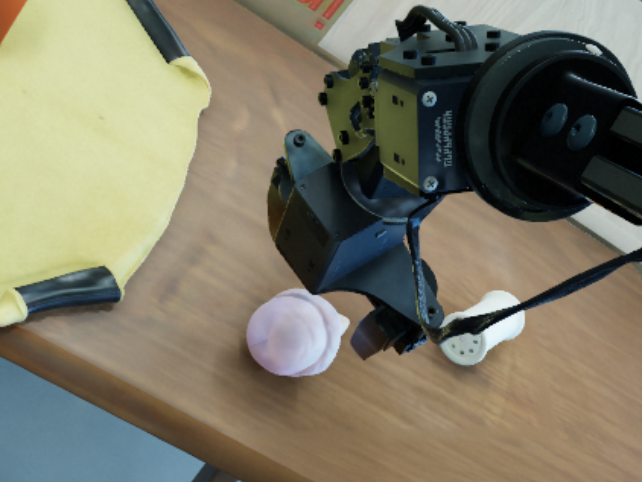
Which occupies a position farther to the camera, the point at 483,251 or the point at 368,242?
the point at 483,251

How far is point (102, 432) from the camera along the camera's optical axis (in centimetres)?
105.2

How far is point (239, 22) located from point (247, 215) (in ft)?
0.56

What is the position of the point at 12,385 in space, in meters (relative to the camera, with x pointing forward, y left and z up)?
(1.022, 0.270, -0.127)

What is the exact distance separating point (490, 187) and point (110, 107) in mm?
344

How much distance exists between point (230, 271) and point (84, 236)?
0.08 meters

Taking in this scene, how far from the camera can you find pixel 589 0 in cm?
75.1

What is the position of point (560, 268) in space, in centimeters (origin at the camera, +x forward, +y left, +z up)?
(79.3, -16.2, -1.8)

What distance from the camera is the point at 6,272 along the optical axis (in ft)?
1.63

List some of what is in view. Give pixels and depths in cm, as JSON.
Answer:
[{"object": "ice cream cone toy", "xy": [306, 324], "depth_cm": 53.2}]

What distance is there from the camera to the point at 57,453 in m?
1.08

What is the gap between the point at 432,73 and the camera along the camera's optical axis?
0.31m

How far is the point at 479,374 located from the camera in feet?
2.17

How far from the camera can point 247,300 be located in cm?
58.1

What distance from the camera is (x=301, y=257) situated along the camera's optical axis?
1.471ft

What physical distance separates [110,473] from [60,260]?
61.3cm

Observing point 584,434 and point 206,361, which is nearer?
point 206,361

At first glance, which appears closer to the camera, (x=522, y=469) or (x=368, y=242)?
(x=368, y=242)
